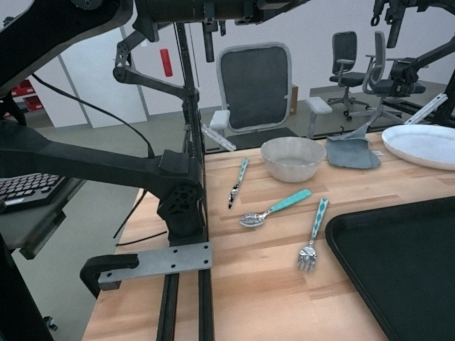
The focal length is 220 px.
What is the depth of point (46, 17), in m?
0.215
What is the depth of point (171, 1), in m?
0.214
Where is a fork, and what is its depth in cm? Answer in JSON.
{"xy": [303, 253], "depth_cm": 38.2}
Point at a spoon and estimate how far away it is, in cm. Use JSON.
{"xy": [247, 221], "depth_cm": 45.2}
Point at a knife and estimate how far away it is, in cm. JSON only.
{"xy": [234, 188], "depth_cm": 56.0}
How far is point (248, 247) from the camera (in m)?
0.406
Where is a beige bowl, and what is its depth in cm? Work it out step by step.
Pixel: (296, 166)
Edges: (263, 159), (323, 159)
Size in the image = 323 - 263 = 60 px
True size ≈ 14.3 cm
Distance from the camera = focal length * true size / size in the image = 220 * 14.3 / 60 = 52.4 cm
